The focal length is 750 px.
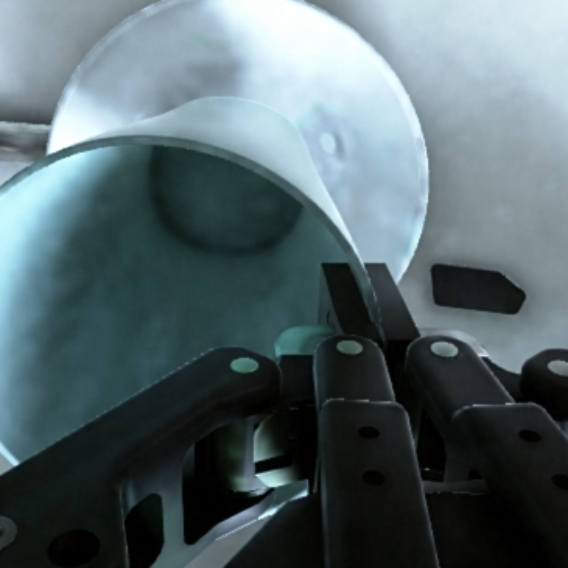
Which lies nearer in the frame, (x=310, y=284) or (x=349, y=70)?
(x=310, y=284)

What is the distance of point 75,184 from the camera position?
18.7cm

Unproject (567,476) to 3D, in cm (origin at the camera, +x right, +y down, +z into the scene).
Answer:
(3.4, 2.3, 9.3)

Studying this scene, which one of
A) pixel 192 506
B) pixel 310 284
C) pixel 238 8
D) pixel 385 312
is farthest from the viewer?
pixel 238 8

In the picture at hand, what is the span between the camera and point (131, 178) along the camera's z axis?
0.238 m

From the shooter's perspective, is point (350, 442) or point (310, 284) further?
point (310, 284)

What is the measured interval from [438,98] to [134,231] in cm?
12.9

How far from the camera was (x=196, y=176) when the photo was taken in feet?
0.855

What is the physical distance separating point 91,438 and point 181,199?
0.561 ft

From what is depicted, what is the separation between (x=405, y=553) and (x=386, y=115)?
0.675ft

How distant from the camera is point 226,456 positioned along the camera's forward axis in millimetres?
122

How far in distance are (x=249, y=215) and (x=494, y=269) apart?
0.363 ft

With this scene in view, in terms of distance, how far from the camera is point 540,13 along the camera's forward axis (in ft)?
0.906

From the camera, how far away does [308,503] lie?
96 millimetres

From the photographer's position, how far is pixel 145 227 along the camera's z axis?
25.2 cm

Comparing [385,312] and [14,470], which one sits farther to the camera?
[385,312]

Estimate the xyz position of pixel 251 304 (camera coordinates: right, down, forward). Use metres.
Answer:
(-0.011, 0.006, 0.238)

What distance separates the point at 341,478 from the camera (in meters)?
0.090

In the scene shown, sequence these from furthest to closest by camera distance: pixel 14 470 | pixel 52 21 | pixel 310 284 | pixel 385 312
pixel 52 21 → pixel 310 284 → pixel 385 312 → pixel 14 470

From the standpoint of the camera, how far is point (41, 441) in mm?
169

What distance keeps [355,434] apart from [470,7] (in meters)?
0.224

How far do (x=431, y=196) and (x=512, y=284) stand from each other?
0.163 ft

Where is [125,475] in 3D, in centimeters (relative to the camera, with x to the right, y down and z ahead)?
(-2.0, 2.5, 9.7)
